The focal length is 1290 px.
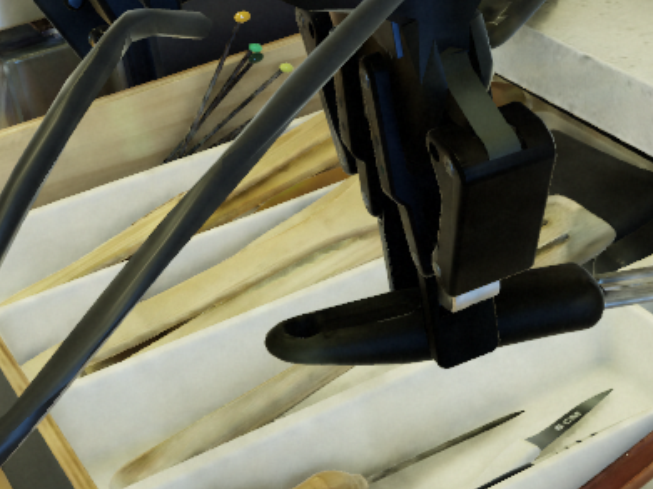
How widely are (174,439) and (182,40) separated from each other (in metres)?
0.333

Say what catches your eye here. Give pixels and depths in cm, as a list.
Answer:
- black handled peeler [535,314]: 41.9 cm

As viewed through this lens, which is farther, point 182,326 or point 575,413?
point 182,326

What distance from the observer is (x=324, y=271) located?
0.726 meters

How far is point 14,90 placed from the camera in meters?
0.869

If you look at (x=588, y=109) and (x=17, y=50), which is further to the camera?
(x=17, y=50)

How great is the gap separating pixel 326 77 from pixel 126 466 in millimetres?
469

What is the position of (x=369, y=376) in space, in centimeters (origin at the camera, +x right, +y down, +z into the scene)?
(2.3, 7.1, 69.1)

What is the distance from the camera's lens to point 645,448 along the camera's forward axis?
1.841 ft

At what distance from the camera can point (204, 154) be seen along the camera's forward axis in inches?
33.22

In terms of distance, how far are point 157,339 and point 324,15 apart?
0.349m

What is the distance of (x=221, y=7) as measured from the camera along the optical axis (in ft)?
2.896

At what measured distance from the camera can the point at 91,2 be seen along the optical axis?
9.95 inches

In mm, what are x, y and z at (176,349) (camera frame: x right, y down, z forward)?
(-77, 54, 665)

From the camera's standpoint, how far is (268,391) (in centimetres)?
65.0

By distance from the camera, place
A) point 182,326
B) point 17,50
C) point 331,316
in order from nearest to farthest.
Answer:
1. point 331,316
2. point 182,326
3. point 17,50

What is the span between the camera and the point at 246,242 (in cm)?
76.9

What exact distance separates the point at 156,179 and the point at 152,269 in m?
0.669
